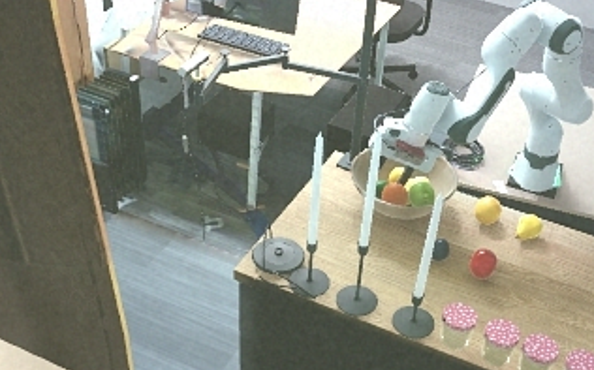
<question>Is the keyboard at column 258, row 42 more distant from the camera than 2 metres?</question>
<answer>Yes</answer>
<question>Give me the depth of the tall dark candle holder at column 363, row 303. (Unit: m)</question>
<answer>Somewhere near 2.02 metres.</answer>
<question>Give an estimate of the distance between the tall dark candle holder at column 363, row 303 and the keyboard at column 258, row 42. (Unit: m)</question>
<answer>Best guess: 1.76 metres.</answer>
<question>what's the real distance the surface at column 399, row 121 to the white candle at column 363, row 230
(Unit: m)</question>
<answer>It's about 0.48 metres.</answer>
